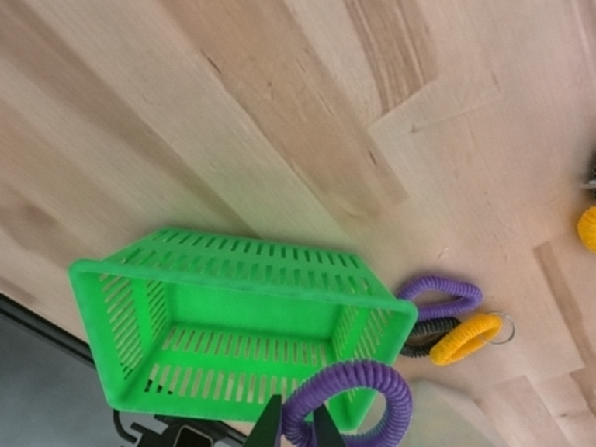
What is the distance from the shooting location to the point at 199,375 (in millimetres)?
252

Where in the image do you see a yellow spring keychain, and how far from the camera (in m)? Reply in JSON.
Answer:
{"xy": [445, 355], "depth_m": 0.194}

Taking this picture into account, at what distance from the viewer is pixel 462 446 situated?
0.196 meters

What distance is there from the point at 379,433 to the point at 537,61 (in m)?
0.178

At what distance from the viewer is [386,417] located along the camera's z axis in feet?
0.352

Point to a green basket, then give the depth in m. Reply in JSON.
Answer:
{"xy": [278, 297], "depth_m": 0.201}

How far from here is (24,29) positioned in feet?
0.411

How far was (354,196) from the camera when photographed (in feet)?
0.539

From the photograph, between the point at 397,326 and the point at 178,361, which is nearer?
the point at 397,326

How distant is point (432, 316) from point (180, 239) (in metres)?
0.177

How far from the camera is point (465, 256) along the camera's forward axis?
18.5 cm

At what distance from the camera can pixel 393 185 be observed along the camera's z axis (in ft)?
0.527

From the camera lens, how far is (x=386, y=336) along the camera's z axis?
0.477 ft

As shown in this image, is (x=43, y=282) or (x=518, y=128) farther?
(x=43, y=282)

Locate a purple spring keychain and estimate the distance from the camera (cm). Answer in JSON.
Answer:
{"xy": [330, 380], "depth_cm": 9.9}

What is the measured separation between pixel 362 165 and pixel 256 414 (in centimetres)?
16.8

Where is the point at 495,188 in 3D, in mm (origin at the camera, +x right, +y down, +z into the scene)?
(114, -20, 161)

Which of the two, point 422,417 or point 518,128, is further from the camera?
point 422,417

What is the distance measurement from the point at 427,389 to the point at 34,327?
331mm

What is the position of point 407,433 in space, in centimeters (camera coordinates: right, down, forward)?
(8.1, 15.7, 20.8)
